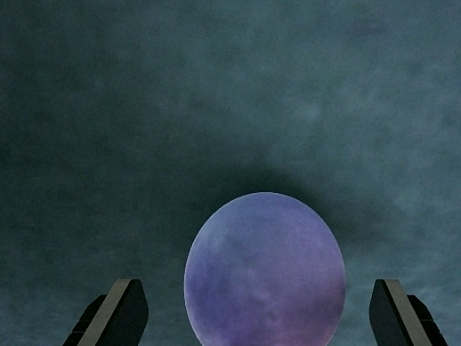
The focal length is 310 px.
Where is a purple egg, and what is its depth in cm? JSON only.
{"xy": [249, 285], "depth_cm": 8.7}
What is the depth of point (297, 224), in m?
0.095
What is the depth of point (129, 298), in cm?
10.3
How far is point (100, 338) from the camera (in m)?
0.088
